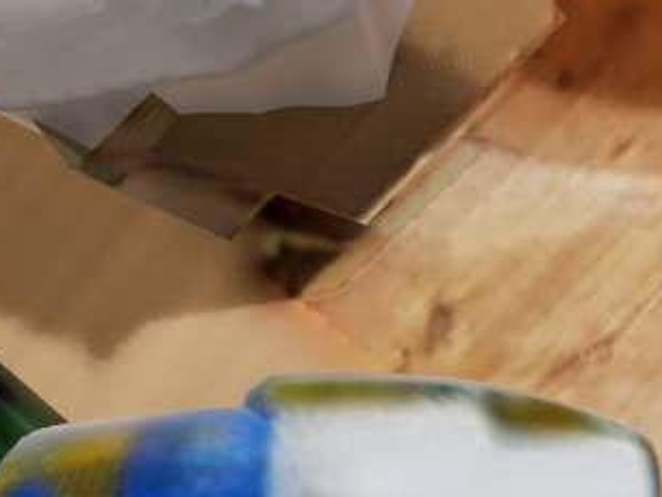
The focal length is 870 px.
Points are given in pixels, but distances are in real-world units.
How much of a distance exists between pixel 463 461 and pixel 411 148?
148 millimetres

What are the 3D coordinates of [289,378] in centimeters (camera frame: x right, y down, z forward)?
(-0.4, 1.5, 9.9)

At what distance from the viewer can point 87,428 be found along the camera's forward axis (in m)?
0.093

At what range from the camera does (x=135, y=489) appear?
0.083 metres

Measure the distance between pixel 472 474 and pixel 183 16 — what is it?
12.2cm

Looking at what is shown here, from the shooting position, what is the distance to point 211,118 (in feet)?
0.658

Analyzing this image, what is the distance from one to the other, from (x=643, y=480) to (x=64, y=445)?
0.204 feet

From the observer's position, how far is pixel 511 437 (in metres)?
0.092

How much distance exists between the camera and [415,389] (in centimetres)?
9.6

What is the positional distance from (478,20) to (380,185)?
1.94 inches

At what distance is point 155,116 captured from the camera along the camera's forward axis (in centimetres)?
18.9

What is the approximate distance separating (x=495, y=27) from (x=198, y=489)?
0.165m

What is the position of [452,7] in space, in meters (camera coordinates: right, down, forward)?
(0.029, -0.057, 0.209)

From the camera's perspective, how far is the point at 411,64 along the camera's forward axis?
0.699 feet

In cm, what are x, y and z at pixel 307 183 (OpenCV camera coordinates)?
(-0.5, -1.6, 22.3)

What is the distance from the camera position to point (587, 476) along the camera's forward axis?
0.301 feet

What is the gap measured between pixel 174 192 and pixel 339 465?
0.149 m

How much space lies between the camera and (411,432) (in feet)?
0.297
